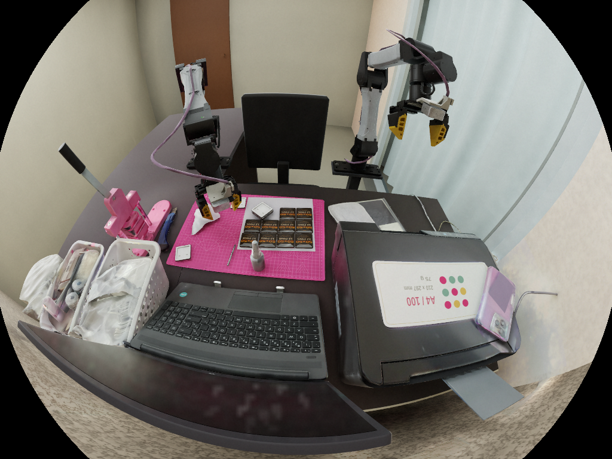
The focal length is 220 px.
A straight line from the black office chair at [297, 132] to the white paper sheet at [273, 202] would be forty-nine centimetres long.
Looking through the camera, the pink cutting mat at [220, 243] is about fifty-nine centimetres away.
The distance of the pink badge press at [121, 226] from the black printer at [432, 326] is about seventy-five centimetres.
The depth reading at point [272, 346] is thirty-four centimetres.
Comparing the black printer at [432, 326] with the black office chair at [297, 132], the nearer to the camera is the black printer.
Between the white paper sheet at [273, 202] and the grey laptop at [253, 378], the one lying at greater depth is the white paper sheet.
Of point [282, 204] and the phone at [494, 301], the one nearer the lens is the phone at [494, 301].
